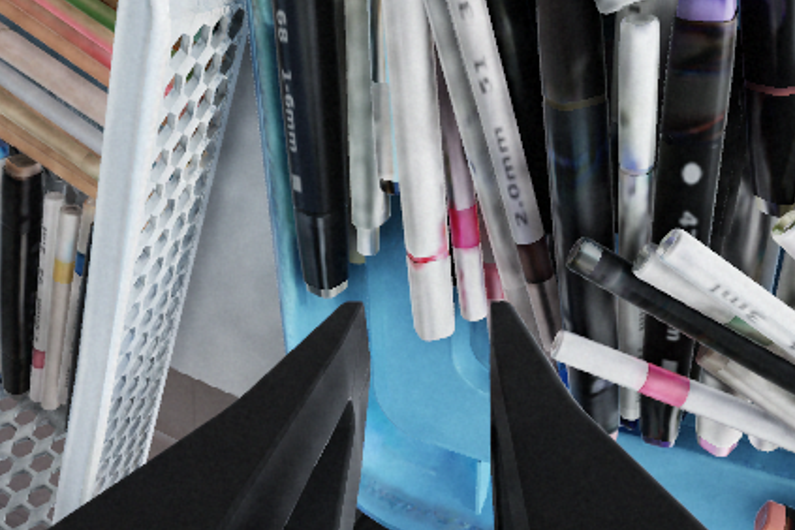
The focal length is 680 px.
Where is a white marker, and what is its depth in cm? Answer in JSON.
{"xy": [694, 254], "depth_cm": 15.8}
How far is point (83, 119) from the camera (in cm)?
27.4
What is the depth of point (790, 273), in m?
0.172
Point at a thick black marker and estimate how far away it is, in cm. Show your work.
Pixel: (312, 89)
Opposite edges: (283, 118), (341, 113)
Apparent size = sqrt((341 - 283)**2 + (118 - 113)**2) = 58 px
Real size ~ 1.8 cm
Distance = focal length * real size / apparent size = 680 * 1.8 / 58 = 21.1 cm
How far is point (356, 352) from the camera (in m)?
0.096
